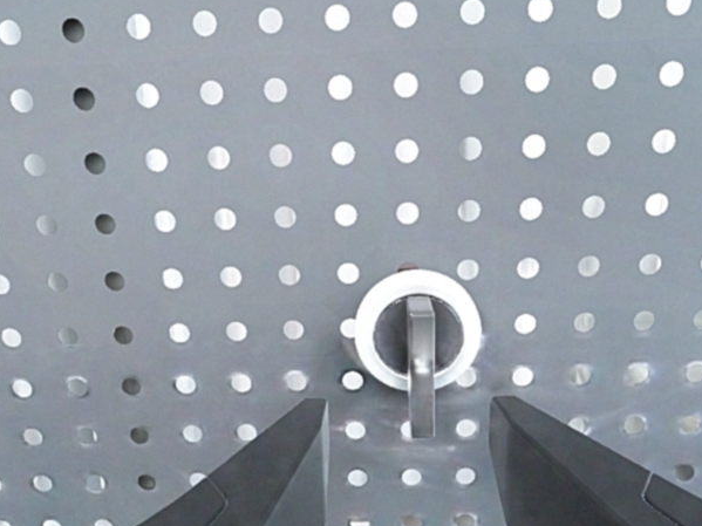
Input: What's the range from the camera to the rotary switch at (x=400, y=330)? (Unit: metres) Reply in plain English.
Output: Looking through the camera, the rotary switch at (x=400, y=330) is about 0.159 m away.
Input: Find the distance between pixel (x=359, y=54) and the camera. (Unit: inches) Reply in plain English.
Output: Pixel (x=359, y=54) has a depth from the camera of 5.7 in.
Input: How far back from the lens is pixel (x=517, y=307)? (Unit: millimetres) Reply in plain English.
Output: Relative to the camera, pixel (x=517, y=307) sits at a depth of 162 mm.
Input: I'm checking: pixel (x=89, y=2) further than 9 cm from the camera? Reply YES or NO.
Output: YES
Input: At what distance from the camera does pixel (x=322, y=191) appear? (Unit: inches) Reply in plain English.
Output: The depth of pixel (x=322, y=191) is 6.1 in.
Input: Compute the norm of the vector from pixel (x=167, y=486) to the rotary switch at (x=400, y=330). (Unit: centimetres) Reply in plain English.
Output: The vector from pixel (x=167, y=486) to the rotary switch at (x=400, y=330) has a length of 8.8 cm.
